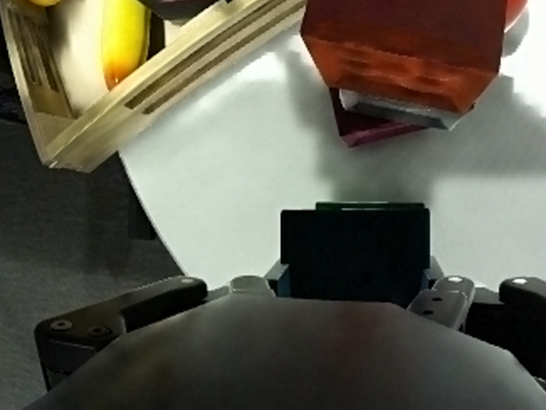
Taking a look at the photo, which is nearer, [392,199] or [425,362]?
[425,362]

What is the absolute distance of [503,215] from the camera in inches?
9.56

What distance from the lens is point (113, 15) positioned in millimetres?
263

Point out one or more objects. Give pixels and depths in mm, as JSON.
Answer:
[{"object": "maroon block", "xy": [355, 123], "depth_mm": 213}, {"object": "orange block", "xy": [447, 0], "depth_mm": 103}]

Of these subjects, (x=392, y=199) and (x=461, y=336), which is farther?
(x=392, y=199)

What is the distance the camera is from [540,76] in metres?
0.235

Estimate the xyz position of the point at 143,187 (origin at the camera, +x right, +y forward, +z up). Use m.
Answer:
(-0.091, 0.302, 0.010)

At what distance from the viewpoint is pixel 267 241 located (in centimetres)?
28.0

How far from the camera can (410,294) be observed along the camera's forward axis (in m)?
0.149

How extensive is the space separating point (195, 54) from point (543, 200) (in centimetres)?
23.4

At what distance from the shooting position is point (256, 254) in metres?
0.282

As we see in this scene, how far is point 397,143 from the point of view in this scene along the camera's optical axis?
25.9cm

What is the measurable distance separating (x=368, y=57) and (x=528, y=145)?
6.80 inches

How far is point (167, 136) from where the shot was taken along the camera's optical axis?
298 millimetres

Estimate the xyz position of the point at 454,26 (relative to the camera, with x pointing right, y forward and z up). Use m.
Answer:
(0.047, 0.103, 0.047)

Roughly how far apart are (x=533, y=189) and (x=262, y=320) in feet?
0.836

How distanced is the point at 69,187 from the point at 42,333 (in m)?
1.219
